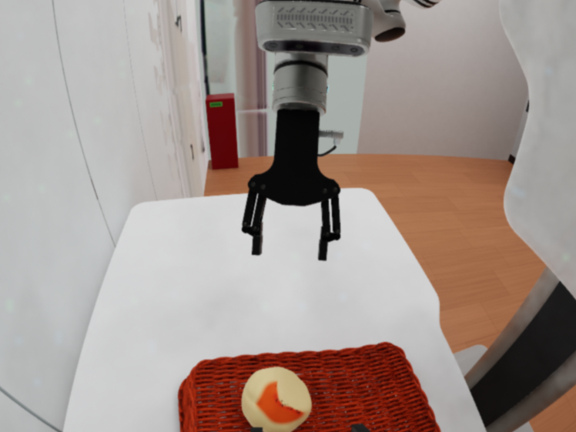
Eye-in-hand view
viewer distance to the round pastry at pixel column 268, row 400:
211 mm.
the spot at column 132, row 402 observed depth:
316 mm.
the spot at column 293, row 8 distance to camera:
215 mm.
range the round pastry at pixel column 268, row 400 to the spot at column 260, row 333:
215 mm.
the spot at column 424, row 341 depth:
412 mm.
larger camera distance the spot at column 339, row 250 or the spot at column 260, row 333:
The spot at column 339, row 250.
the spot at column 153, row 336 → the spot at column 293, row 8 length:
438 mm.
